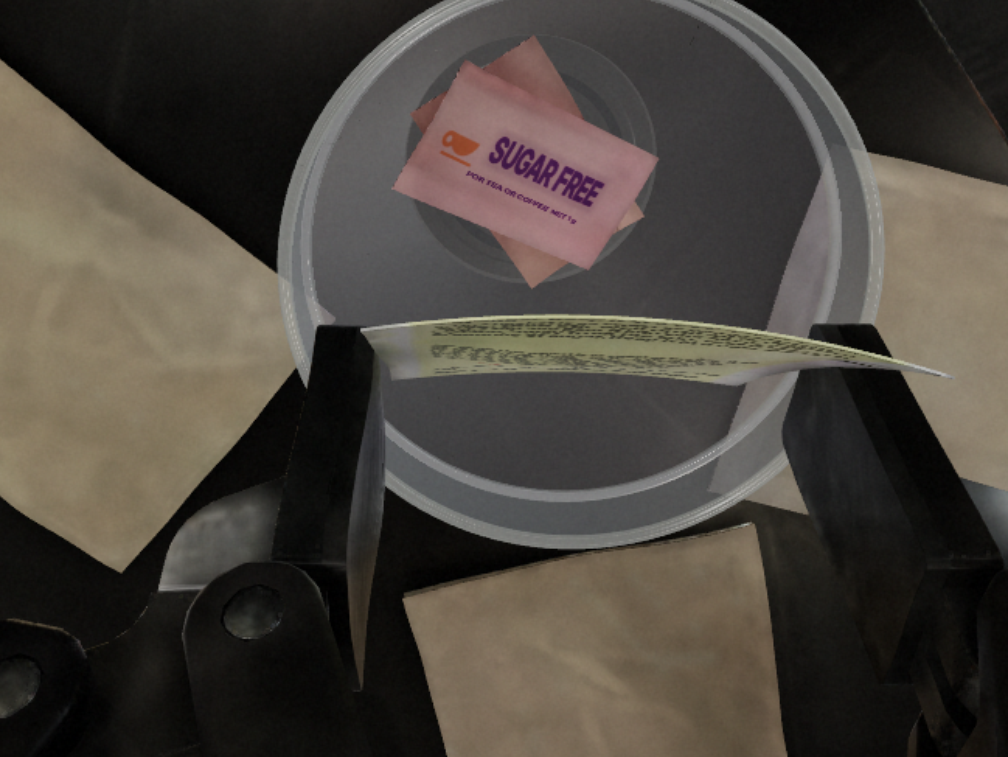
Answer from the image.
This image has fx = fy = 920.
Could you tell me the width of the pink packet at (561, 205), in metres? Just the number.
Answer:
0.035
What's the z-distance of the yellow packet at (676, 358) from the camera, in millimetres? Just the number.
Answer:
107
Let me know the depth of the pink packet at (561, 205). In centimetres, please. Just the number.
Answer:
23.3
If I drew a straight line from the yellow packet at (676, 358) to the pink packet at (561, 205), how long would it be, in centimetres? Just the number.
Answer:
12.7
